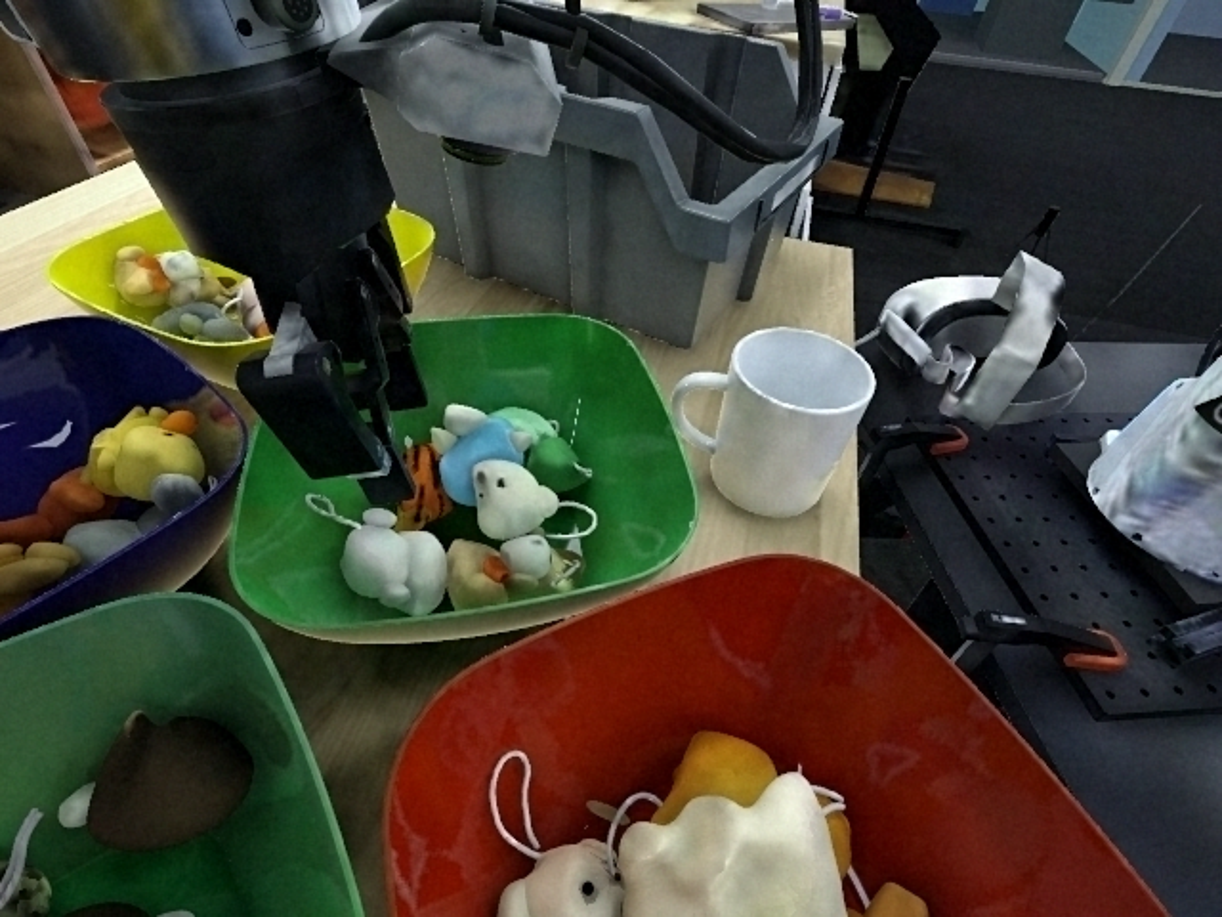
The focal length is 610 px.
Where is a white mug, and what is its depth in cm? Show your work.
Pixel: (770, 386)
Edges: (721, 492), (805, 330)
Span in the image = √((805 - 721)² + (492 - 330)²) = 182 px
Actual span ≈ 10.9 cm
Depth = focal length · actual span / span in the image = 610 · 10.9 / 182 = 36.5 cm
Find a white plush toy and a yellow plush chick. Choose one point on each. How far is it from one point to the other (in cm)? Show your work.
White plush toy: at (405, 585), depth ≈ 29.6 cm
Yellow plush chick: at (165, 447), depth ≈ 29.7 cm
Difference in the image plane ≈ 13.6 cm
Depth difference = 29.7 - 29.6 = 0.1 cm
Total distance = √(difference in the image plane² + depth difference²) = √(13.6² + 0.1²) = 13.6 cm
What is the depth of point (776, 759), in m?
0.264
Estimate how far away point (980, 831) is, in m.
0.211
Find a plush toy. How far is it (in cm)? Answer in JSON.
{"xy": [480, 447], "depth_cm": 31.0}
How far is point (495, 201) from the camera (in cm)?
49.5
